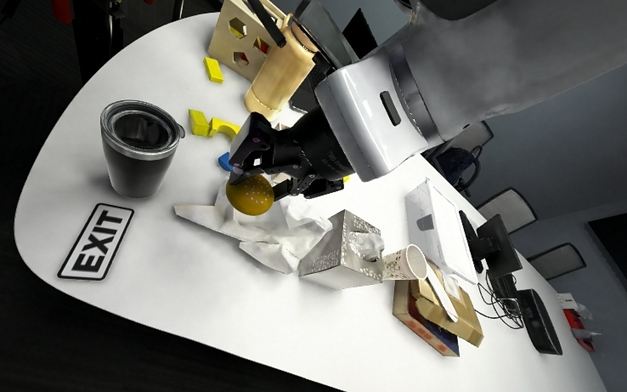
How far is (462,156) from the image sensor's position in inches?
63.68

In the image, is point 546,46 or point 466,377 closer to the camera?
point 546,46

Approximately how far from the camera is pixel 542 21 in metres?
0.101

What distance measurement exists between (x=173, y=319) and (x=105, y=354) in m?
0.741

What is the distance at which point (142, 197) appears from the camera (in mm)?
337

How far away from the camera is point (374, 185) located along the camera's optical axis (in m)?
0.799

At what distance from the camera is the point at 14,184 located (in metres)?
0.769

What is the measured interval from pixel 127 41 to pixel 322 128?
5.583 ft

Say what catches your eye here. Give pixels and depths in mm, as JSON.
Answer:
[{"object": "toy bun", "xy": [257, 201], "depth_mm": 278}, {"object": "exit sticker", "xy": [98, 239], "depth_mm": 292}, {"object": "tissue box", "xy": [340, 247], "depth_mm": 386}, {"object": "black tumbler", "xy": [138, 167], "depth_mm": 260}, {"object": "black monitor", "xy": [490, 241], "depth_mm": 1018}]

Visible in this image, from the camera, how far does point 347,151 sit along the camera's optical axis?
0.411 feet

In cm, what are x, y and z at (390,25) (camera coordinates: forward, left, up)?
(166.5, -58.3, 128.3)

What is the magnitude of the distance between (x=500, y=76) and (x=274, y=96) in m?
0.472

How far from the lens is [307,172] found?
0.242 metres

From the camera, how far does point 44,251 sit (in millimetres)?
263

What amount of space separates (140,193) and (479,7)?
40.5cm

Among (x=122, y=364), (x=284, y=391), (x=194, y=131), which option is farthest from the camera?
(x=284, y=391)

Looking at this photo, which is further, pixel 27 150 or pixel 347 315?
pixel 27 150

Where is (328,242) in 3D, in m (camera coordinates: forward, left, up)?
(0.423, -0.029, -0.091)
